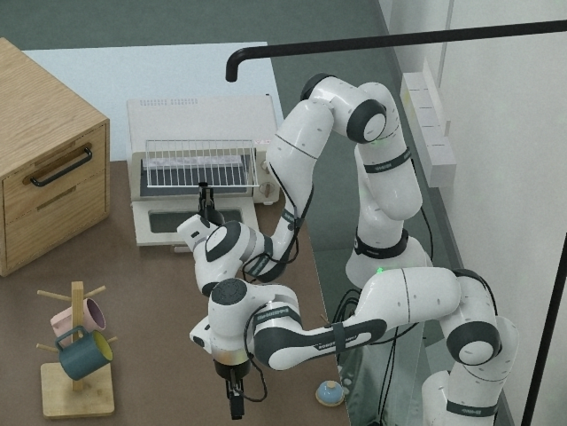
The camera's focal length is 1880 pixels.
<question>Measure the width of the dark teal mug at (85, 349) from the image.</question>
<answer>Looks like 0.12 m.</answer>
